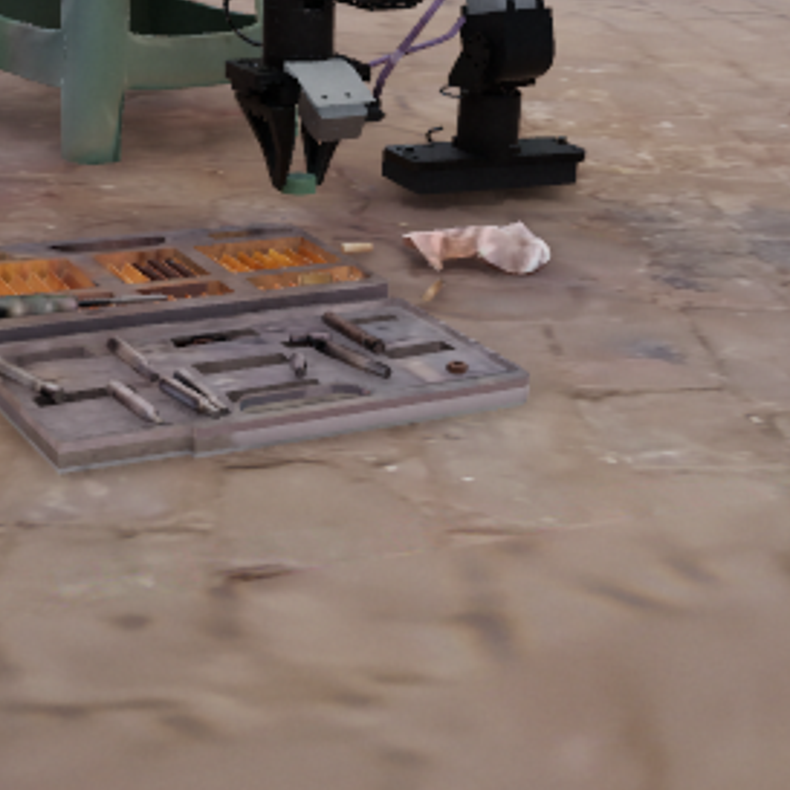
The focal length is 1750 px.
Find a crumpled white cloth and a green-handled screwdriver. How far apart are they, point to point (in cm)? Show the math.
Crumpled white cloth: at (499, 244), depth ~ 149.6 cm
Green-handled screwdriver: at (47, 302), depth ~ 124.2 cm
Offset in the image plane ~ 33.0 cm
Depth offset = 149.6 - 124.2 = 25.4 cm
Distance = sqrt(offset in the image plane**2 + depth offset**2) = sqrt(33.0**2 + 25.4**2) = 41.6 cm
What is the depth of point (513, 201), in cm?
175.2
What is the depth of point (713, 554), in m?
1.005
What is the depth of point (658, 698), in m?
0.847
